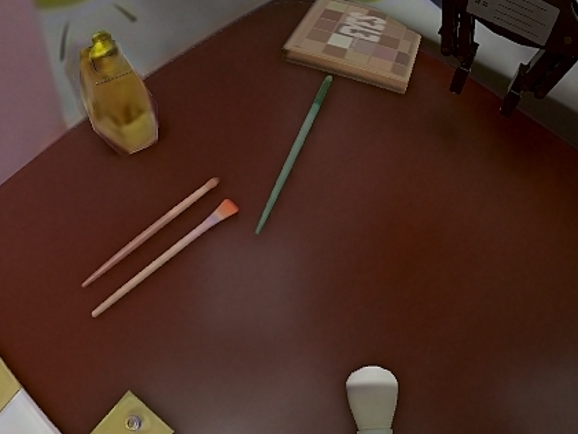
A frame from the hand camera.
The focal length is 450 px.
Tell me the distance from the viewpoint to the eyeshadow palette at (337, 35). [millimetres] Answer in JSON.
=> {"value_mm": 358}
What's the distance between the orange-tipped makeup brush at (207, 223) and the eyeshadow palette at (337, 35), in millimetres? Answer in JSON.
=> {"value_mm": 204}
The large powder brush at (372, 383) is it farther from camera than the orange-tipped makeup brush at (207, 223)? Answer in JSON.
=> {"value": false}
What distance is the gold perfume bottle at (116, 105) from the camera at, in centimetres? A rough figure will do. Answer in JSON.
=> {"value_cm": 26}
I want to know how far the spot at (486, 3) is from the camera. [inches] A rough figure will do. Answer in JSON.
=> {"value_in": 8}
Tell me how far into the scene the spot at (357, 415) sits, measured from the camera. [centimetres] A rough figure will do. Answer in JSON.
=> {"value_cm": 20}
